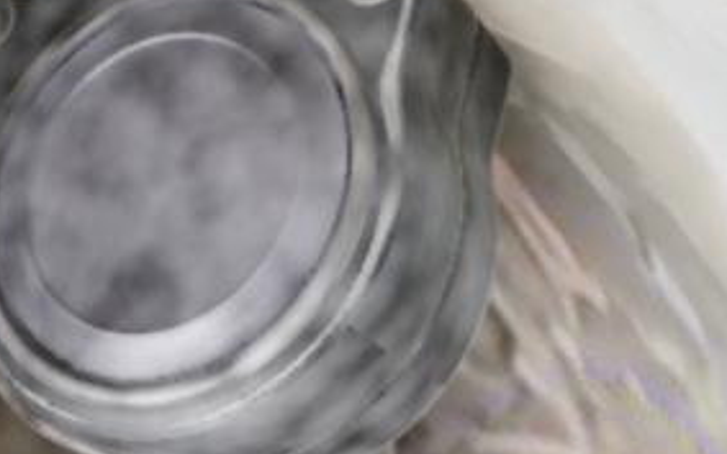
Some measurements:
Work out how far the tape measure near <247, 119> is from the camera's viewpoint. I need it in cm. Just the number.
23.5
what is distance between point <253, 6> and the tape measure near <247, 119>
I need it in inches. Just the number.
0.6
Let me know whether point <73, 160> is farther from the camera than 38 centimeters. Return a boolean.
false
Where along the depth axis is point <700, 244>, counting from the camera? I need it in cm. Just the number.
24.9
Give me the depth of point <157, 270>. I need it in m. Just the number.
0.233
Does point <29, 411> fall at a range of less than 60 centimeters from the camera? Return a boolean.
true
